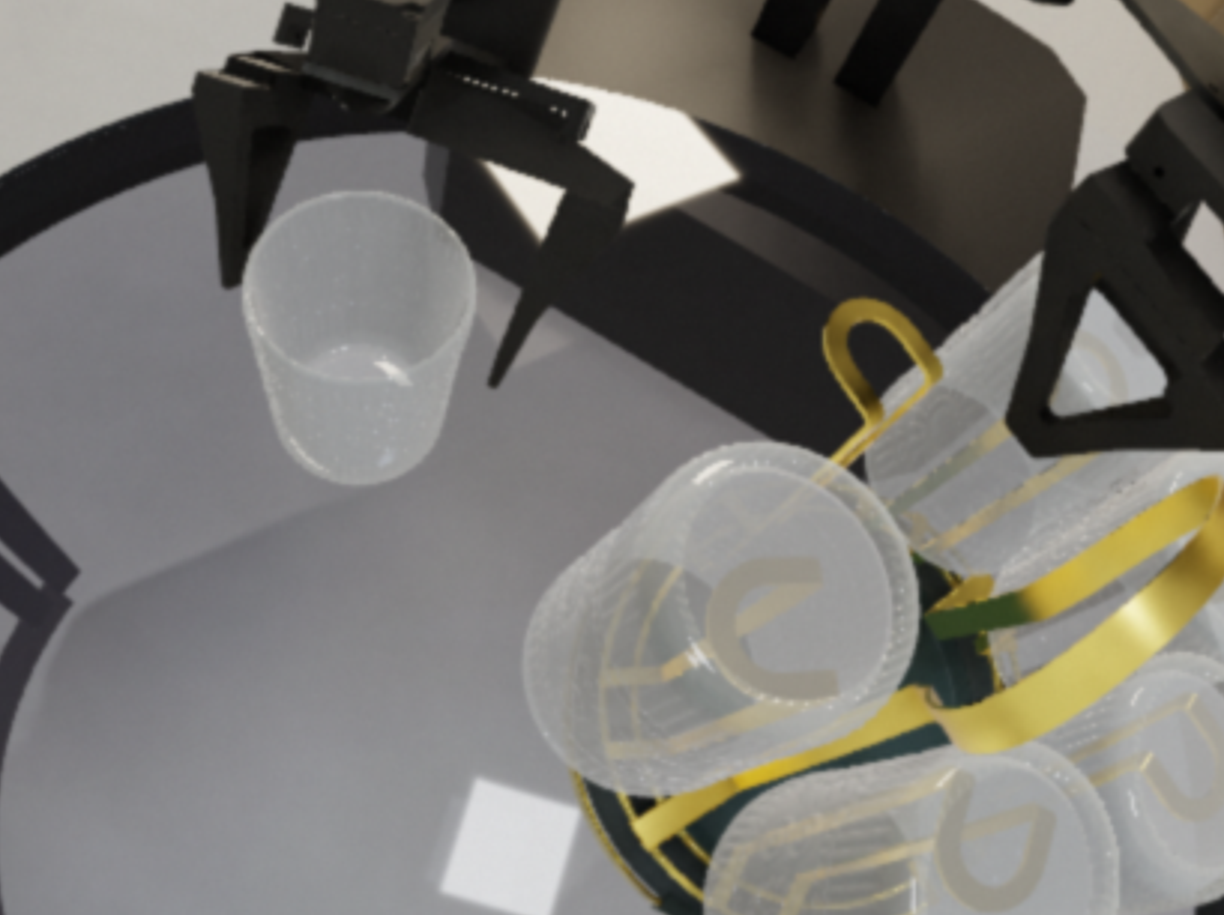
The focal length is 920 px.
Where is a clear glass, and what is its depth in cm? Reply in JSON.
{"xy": [330, 315], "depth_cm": 36.7}
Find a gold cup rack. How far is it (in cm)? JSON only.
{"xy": [1096, 665], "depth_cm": 15.3}
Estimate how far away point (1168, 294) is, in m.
0.16
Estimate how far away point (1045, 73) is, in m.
0.98
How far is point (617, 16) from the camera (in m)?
0.83
